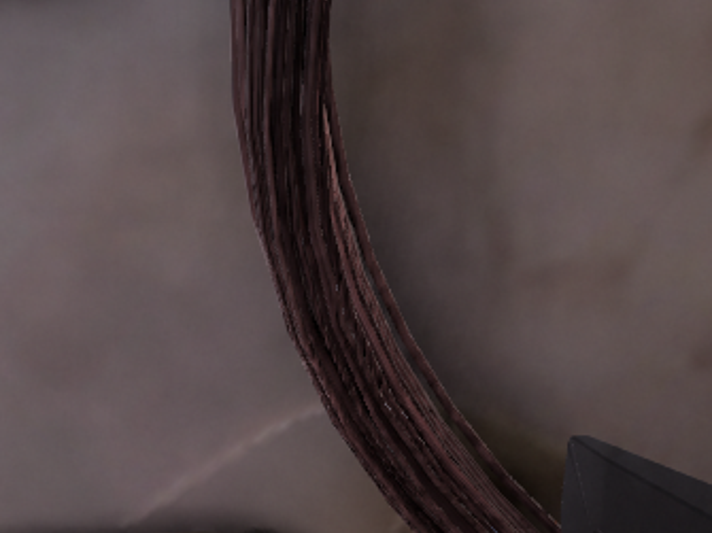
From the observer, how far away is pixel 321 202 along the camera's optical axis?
203 mm

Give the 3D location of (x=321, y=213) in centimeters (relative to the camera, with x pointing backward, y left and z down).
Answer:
(-20.4, 0.6, -1.0)

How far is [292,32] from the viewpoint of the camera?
18.4 cm

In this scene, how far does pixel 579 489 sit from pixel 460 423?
0.338ft

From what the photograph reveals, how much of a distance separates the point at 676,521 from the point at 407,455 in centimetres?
11.6

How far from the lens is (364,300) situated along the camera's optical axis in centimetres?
22.2

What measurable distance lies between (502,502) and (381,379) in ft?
0.189

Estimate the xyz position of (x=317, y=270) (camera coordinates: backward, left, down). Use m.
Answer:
(-0.211, 0.007, 0.001)

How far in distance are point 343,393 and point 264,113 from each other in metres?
0.062

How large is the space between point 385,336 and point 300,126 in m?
0.057

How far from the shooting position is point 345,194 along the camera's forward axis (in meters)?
0.224

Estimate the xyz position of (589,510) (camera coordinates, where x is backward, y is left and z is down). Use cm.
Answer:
(-14.3, -2.9, 3.1)

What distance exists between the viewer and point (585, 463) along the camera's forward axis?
145 millimetres

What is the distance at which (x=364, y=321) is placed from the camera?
0.710 ft

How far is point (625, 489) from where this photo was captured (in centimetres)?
13.0

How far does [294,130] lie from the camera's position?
0.649ft

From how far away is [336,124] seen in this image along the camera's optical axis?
0.712 ft
